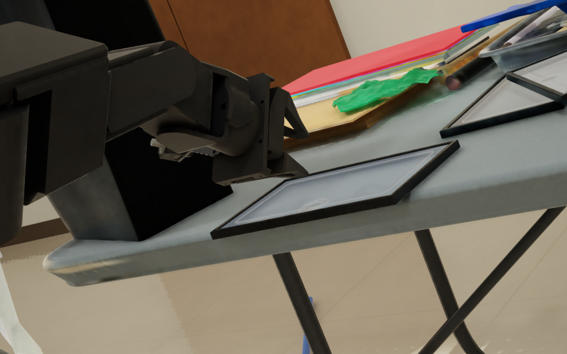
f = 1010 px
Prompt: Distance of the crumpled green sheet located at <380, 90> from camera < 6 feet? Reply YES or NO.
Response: YES

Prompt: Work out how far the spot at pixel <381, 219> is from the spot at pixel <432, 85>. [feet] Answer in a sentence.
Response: In the real scene, the spot at pixel <381, 219> and the spot at pixel <432, 85> are separated by 1.8 feet, point to point.

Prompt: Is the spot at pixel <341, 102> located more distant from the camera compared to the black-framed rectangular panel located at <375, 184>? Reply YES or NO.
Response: YES

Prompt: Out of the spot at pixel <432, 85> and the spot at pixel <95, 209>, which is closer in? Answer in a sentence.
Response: The spot at pixel <432, 85> and the spot at pixel <95, 209> differ in depth, and the closer of them is the spot at pixel <95, 209>.

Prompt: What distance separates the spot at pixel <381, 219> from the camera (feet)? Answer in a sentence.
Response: Along the camera's viewing axis, the spot at pixel <381, 219> is 3.3 feet out.

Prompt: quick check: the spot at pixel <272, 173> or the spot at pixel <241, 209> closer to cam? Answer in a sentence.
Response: Comparing the spot at pixel <272, 173> and the spot at pixel <241, 209>, the smaller distance from the camera belongs to the spot at pixel <272, 173>.

